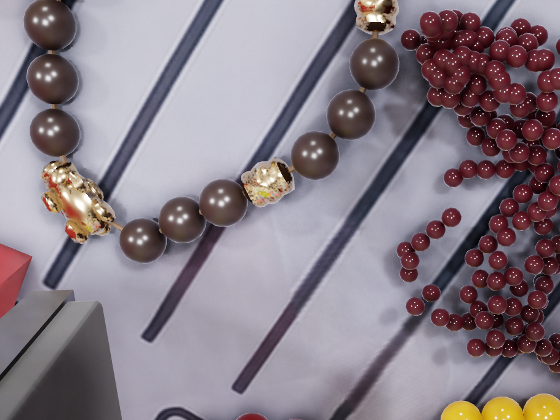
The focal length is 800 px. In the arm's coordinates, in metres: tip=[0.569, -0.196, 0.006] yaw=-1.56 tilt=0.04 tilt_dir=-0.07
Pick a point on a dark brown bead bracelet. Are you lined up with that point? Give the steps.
Dark brown bead bracelet: pixel (375, 69)
Spot straight below the gripper: (361, 210)
Gap right in the picture ≈ 0.002 m
Gap up in the picture ≈ 0.023 m
Picture right, in the arm's axes = (cos(yaw), sin(yaw)) = (cos(-1.56), sin(-1.56)) = (0.011, -1.000)
Picture up, in the arm's axes = (-sin(yaw), cos(yaw)) = (1.000, 0.011)
Move = gap right × picture right + gap up × picture up = 0.002 × (0.011, -1.000) + 0.023 × (1.000, 0.011) = (0.023, -0.002) m
New position = tip + move = (0.569, -0.196) + (0.023, -0.002) = (0.592, -0.198) m
Length of the move = √(0.023² + (-0.002)²) = 0.023 m
Lined up (within 0.02 m)? 0.023 ≥ 0.02, so no
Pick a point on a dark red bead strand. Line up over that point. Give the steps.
Dark red bead strand: pixel (513, 43)
Spot straight below the gripper: (361, 210)
Gap right in the picture ≈ 0.023 m
Gap up in the picture ≈ 0.027 m
Picture right, in the arm's axes = (cos(yaw), sin(yaw)) = (cos(-1.56), sin(-1.56)) = (0.011, -1.000)
Picture up, in the arm's axes = (-sin(yaw), cos(yaw)) = (1.000, 0.011)
Move = gap right × picture right + gap up × picture up = 0.023 × (0.011, -1.000) + 0.027 × (1.000, 0.011) = (0.027, -0.023) m
New position = tip + move = (0.569, -0.196) + (0.027, -0.023) = (0.596, -0.219) m
Length of the move = √(0.027² + (-0.023)²) = 0.035 m
Already lined up (within 0.02 m)? 0.035 ≥ 0.02, so no
